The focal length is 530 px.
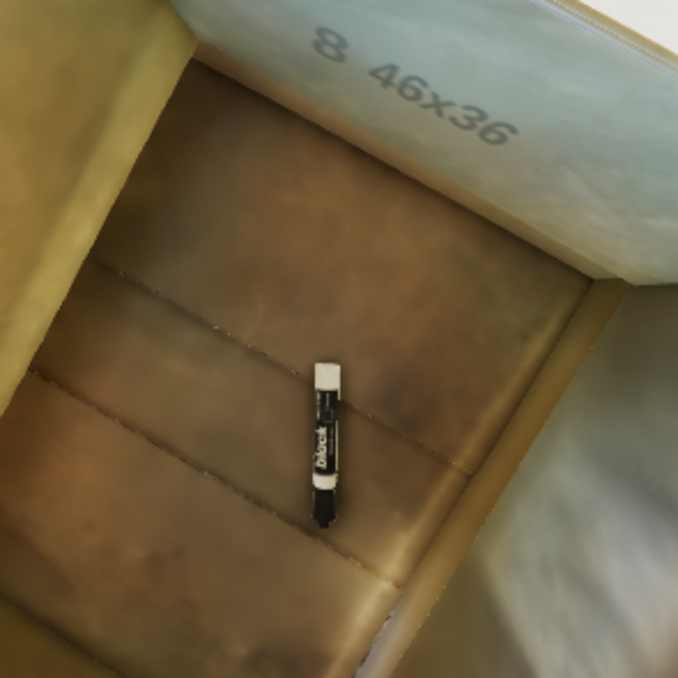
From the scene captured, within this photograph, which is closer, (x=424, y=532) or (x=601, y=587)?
(x=601, y=587)

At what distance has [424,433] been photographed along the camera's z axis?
414 mm

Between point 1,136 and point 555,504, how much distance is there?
0.33 m

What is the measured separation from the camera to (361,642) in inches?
16.89

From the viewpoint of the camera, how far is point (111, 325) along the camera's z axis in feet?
1.36

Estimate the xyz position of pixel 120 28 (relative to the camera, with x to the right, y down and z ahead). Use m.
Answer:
(-0.114, -0.161, 0.259)

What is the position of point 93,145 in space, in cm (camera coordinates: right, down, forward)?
(-13.8, -10.8, 28.3)

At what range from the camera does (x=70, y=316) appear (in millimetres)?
413

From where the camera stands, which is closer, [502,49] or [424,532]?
[502,49]

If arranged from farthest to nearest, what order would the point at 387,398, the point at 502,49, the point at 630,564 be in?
the point at 387,398 → the point at 630,564 → the point at 502,49

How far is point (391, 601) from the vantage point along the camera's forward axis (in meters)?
0.43

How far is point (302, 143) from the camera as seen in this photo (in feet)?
1.29

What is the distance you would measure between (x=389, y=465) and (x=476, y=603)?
0.429 ft

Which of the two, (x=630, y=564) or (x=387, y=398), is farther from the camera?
(x=387, y=398)

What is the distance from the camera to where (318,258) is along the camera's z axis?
15.82 inches

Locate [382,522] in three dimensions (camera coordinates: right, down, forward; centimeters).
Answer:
(3.2, 14.0, 42.5)

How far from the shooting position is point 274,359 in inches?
16.14

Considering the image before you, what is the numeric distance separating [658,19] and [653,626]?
1.359ft

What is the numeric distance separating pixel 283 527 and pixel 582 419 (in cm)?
23.7

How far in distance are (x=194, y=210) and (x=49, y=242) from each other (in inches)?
5.02

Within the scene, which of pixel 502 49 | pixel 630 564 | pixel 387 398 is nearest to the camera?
pixel 502 49

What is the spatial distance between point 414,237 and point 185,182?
0.595 ft

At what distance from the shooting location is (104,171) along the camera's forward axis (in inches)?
11.81
